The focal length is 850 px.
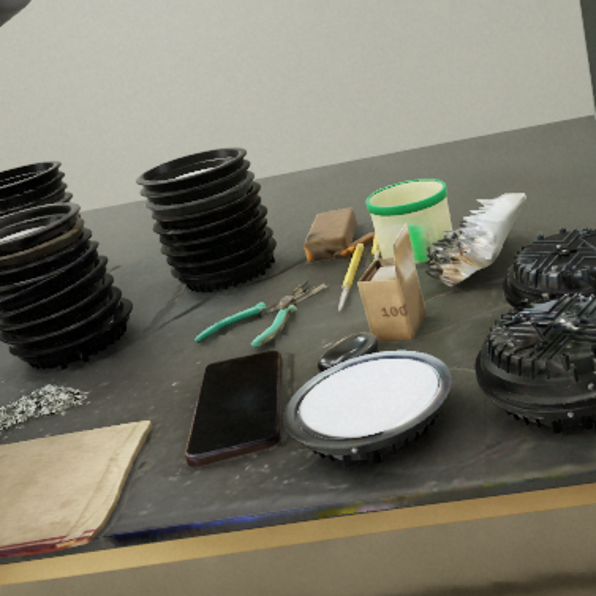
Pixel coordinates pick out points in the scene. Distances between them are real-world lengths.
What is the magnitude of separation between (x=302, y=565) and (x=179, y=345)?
1218mm

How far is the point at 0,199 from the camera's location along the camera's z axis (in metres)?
1.164

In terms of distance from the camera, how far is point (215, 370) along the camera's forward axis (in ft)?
2.825

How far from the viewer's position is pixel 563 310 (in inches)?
26.22

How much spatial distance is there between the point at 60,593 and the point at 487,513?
1.828 m

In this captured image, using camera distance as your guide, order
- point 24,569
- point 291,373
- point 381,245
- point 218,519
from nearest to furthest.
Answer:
point 218,519, point 24,569, point 291,373, point 381,245

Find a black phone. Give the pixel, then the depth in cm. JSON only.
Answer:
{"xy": [245, 396], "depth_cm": 79.9}

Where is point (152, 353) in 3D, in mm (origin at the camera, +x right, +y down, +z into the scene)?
(-155, 58, 973)

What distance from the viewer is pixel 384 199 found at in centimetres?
105.8

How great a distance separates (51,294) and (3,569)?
1.111 feet

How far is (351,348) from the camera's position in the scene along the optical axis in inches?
31.49

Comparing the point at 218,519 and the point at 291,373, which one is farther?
the point at 291,373

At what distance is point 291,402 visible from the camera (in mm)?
720

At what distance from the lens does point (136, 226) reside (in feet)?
4.881

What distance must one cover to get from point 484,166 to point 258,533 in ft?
2.665

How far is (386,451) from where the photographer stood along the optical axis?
654 millimetres

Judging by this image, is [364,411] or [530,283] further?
[530,283]

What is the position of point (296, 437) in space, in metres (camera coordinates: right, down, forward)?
(0.001, 0.105, 0.668)
